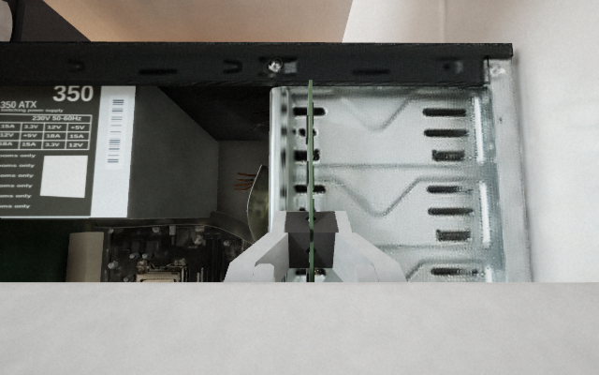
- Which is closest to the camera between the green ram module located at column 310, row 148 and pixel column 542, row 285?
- Pixel column 542, row 285, by the look of it.
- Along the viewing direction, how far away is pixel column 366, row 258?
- About 0.083 metres from the camera.
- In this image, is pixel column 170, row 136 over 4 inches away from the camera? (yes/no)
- Yes.
